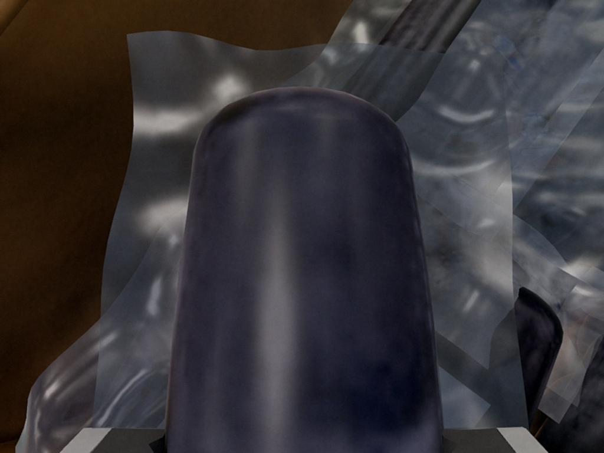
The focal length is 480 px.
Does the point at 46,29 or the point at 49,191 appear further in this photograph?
the point at 49,191

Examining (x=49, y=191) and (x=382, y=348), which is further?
(x=49, y=191)

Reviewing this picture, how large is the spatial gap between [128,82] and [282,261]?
0.08 meters

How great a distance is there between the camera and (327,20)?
0.611 feet

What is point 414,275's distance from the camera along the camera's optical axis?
78 mm

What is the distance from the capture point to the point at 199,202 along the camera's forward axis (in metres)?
0.08

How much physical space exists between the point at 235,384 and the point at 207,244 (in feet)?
0.07

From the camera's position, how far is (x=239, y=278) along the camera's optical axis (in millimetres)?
71

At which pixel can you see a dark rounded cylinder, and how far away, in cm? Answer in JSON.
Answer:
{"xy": [256, 180], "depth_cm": 7.4}

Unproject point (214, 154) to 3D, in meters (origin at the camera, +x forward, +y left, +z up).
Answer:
(0.080, 0.014, 0.012)

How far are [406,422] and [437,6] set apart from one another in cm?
16.0

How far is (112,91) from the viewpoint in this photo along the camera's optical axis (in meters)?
0.12

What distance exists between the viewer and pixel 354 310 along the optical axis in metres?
0.07

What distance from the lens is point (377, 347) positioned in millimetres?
69

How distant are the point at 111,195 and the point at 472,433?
0.12 m

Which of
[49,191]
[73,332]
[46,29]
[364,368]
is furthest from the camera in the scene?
[73,332]

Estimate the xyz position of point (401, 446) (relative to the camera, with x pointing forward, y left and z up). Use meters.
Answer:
(0.068, -0.014, -0.031)

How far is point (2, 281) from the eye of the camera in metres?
0.13
